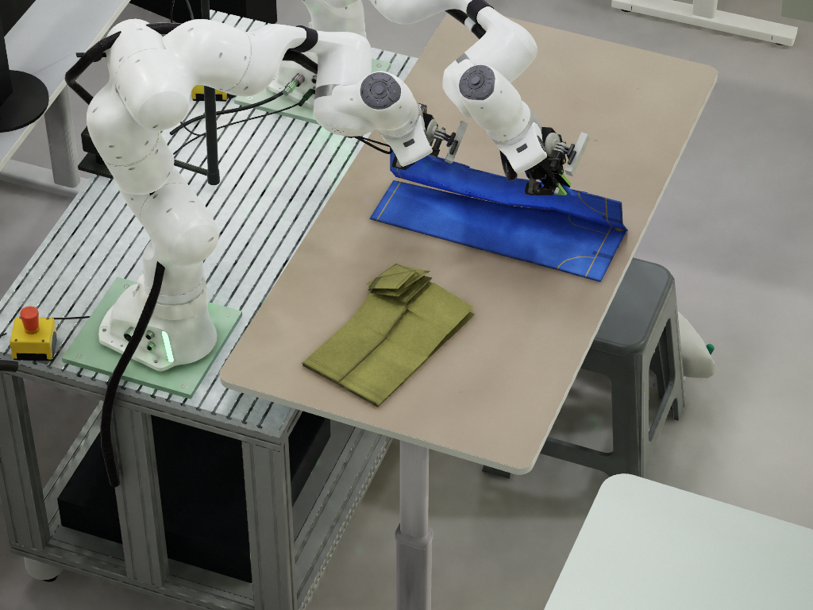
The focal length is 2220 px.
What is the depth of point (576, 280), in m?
4.17
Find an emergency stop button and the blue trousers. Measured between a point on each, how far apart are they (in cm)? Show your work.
Emergency stop button: at (40, 337), depth ~ 419.4 cm
Blue trousers: at (572, 241), depth ~ 424.3 cm
Difference in the image plane ~ 102.4 cm
Depth difference = 424.3 - 419.4 = 4.9 cm
Straight-line distance = sqrt(difference in the image plane**2 + depth difference**2) = sqrt(102.4**2 + 4.9**2) = 102.5 cm
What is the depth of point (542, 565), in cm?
482.3
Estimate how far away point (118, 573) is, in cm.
461.5
